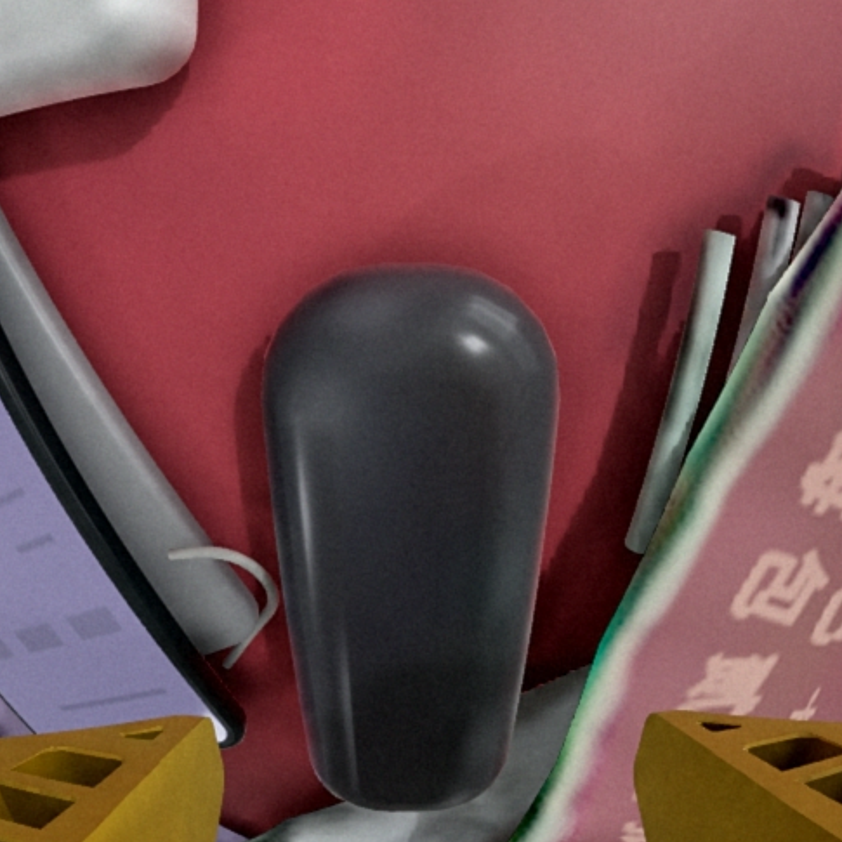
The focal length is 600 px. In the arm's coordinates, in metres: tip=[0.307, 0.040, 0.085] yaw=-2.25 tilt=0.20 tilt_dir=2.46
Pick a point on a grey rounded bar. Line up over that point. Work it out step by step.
Grey rounded bar: at (85, 410)
Going straight down, the gripper lands at: (426, 648)
Gap right in the image ≈ -0.069 m
Gap up in the image ≈ 0.037 m
Image right, in the arm's axes = (cos(yaw), sin(yaw)) = (cos(-2.25), sin(-2.25)) = (-0.628, -0.778)
Image up, in the arm's axes = (-sin(yaw), cos(yaw)) = (0.778, -0.628)
Move = gap right × image right + gap up × image up = -0.069 × (-0.628, -0.778) + 0.037 × (0.778, -0.628) = (0.072, 0.030) m
New position = tip + move = (0.307, 0.040) + (0.072, 0.030) = (0.379, 0.070) m
Length of the move = √(0.072² + 0.030²) = 0.078 m
Lined up already (within 0.02 m)? 0.078 ≥ 0.02, so no
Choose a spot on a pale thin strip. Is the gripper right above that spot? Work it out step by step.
Pale thin strip: at (710, 302)
Going straight down, the gripper lands at: (426, 648)
Gap right in the image ≈ 0.051 m
Gap up in the image ≈ 0.061 m
Image right, in the arm's axes = (cos(yaw), sin(yaw)) = (cos(-2.25), sin(-2.25)) = (-0.628, -0.778)
Image up, in the arm's axes = (-sin(yaw), cos(yaw)) = (0.778, -0.628)
Move = gap right × image right + gap up × image up = 0.051 × (-0.628, -0.778) + 0.061 × (0.778, -0.628) = (0.015, -0.078) m
New position = tip + move = (0.307, 0.040) + (0.015, -0.078) = (0.322, -0.038) m
Length of the move = √(0.015² + (-0.078)²) = 0.079 m
Lined up (within 0.02 m)? 0.079 ≥ 0.02, so no
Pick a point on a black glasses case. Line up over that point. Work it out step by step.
Black glasses case: at (386, 492)
Going straight down, the gripper lands at: (426, 648)
Gap right in the image ≈ -0.007 m
Gap up in the image ≈ 0.033 m
Image right, in the arm's axes = (cos(yaw), sin(yaw)) = (cos(-2.25), sin(-2.25)) = (-0.628, -0.778)
Image up, in the arm's axes = (-sin(yaw), cos(yaw)) = (0.778, -0.628)
Move = gap right × image right + gap up × image up = -0.007 × (-0.628, -0.778) + 0.033 × (0.778, -0.628) = (0.030, -0.015) m
New position = tip + move = (0.307, 0.040) + (0.030, -0.015) = (0.337, 0.025) m
Length of the move = √(0.030² + (-0.015)²) = 0.034 m
Lined up already (within 0.02 m)? 0.034 ≥ 0.02, so no
